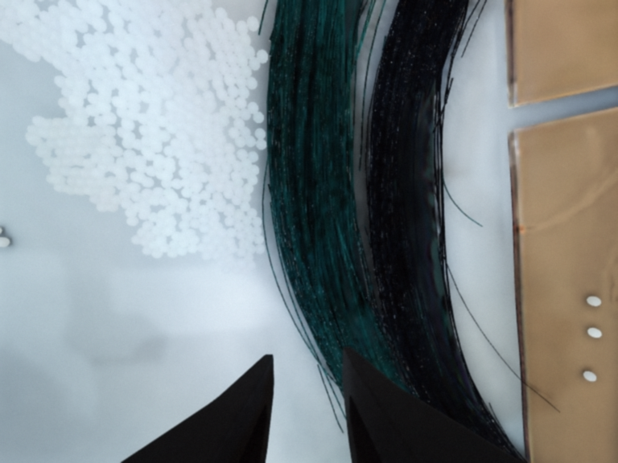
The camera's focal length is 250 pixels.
Q: What depth would a depth sensor at the camera report for point column 24, row 315?
1. 40 millimetres
2. 157 millimetres
3. 80 millimetres
A: 2. 157 millimetres
Q: i need the depth for point column 53, row 310
1. 315 millimetres
2. 446 millimetres
3. 157 millimetres
4. 222 millimetres
A: 3. 157 millimetres
Q: Please tell me the depth of point column 200, row 242 as seen from the camera.
1. 149 millimetres
2. 321 millimetres
A: 1. 149 millimetres
Q: Distance between point column 500, row 223 and point column 200, row 242 please
1. 381 millimetres
2. 180 millimetres
3. 40 millimetres
4. 85 millimetres
A: 2. 180 millimetres
